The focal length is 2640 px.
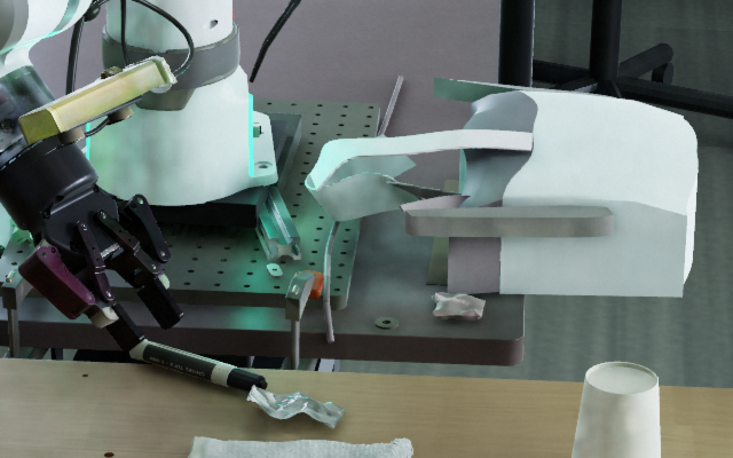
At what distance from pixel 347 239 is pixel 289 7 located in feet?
0.832

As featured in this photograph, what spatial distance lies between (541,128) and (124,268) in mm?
457

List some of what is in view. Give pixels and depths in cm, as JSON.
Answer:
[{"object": "crumpled wrapper", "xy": [329, 410], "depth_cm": 198.1}, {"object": "marker", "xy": [154, 349], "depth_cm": 204.9}, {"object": "small crumpled packet", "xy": [443, 300], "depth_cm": 222.4}]

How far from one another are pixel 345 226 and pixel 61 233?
15.66 inches

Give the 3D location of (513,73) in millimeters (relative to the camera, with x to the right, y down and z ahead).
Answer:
(146, -154, 2622)

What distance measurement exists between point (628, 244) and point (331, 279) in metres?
0.255

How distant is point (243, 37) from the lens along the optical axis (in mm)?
2860

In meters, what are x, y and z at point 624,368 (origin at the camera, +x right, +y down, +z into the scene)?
(0.182, 0.098, 1.858)

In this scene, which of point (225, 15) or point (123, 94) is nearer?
point (123, 94)

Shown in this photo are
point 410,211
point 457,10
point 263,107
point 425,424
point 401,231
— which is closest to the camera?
point 425,424

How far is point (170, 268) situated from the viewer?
2.274 metres

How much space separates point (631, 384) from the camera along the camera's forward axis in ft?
6.021

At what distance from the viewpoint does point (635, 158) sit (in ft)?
7.513

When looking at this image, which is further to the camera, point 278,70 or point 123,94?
point 278,70

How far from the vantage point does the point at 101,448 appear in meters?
1.933

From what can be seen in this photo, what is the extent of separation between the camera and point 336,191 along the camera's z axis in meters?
2.312

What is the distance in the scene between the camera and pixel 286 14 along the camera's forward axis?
2.467 meters

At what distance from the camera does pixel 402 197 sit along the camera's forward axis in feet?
7.606
